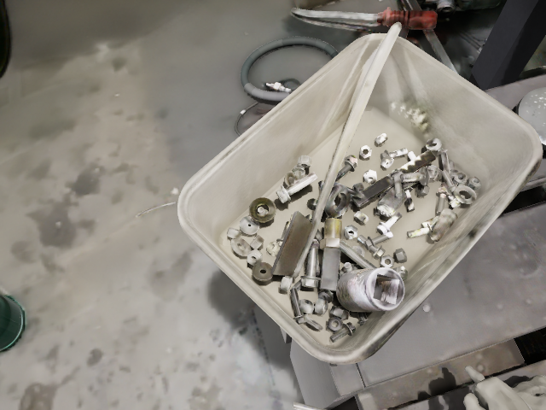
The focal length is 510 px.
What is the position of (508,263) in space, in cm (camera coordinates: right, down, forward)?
(14.8, 3.7, 32.0)

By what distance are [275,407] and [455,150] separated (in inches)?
15.36

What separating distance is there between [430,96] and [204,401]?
1.449ft

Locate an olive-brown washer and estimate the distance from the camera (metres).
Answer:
(265, 219), 0.317 metres

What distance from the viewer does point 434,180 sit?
0.339 metres

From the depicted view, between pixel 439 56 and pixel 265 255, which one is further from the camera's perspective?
pixel 439 56

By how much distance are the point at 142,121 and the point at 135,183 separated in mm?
104

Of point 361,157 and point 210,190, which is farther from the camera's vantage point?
point 361,157

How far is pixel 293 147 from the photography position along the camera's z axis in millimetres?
329

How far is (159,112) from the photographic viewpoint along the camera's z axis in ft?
2.529

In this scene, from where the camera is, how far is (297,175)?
1.082ft

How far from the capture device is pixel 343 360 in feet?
0.779

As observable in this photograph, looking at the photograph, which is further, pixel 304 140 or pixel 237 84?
pixel 237 84

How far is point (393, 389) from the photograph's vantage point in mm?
306

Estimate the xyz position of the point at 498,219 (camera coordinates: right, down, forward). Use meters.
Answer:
(0.148, 0.010, 0.333)

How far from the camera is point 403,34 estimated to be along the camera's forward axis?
79.1 cm

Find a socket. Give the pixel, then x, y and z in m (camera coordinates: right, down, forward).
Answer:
(352, 284), at (0.042, 0.042, 0.271)

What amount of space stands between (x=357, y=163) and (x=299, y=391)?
352 mm

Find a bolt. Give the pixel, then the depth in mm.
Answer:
[423,177], 322 mm

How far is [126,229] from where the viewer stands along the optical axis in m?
0.689
